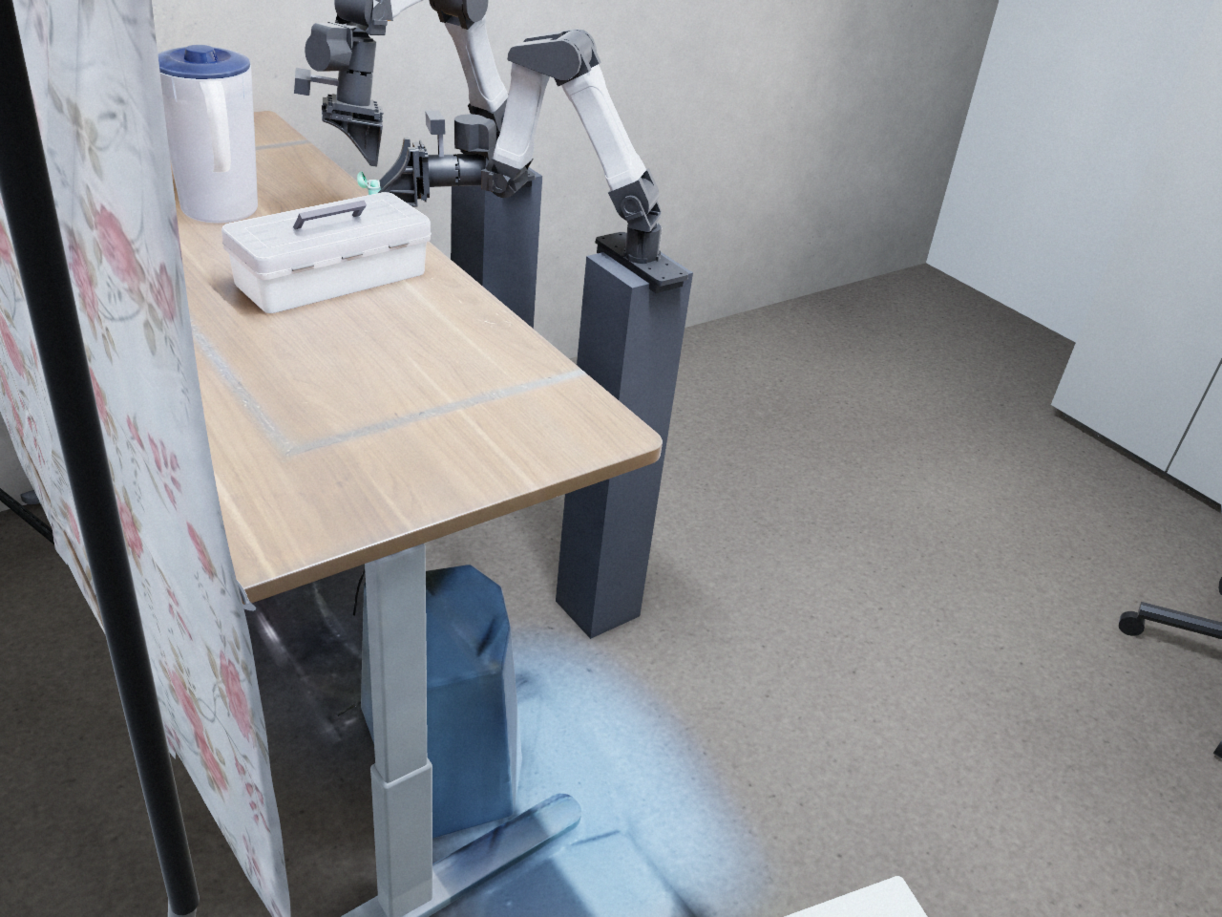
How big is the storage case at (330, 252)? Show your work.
Real span ≈ 32.1 cm
Edges: (232, 272), (430, 232)
Span in pixels = √((430 − 232)² + (272 − 232)²) = 202 px
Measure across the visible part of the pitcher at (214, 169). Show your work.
Real span ≈ 25.4 cm
Edges: (206, 79), (220, 222)
Span in pixels = √((220 − 206)² + (222 − 79)²) = 144 px
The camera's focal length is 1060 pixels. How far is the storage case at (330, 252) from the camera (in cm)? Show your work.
Distance from the camera = focal length × real span ÷ span in pixels = 1060 × 32.1 ÷ 202 = 168.4 cm
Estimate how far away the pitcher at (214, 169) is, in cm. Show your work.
Distance from the camera = focal length × real span ÷ span in pixels = 1060 × 25.4 ÷ 144 = 187.0 cm
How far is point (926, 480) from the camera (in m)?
2.982
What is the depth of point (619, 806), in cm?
200.9
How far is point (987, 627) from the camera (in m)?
2.515
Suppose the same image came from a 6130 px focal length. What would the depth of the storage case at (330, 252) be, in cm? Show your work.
Distance from the camera = focal length × real span ÷ span in pixels = 6130 × 32.1 ÷ 202 = 974.1 cm
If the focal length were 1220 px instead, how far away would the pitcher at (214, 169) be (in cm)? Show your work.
Distance from the camera = focal length × real span ÷ span in pixels = 1220 × 25.4 ÷ 144 = 215.2 cm
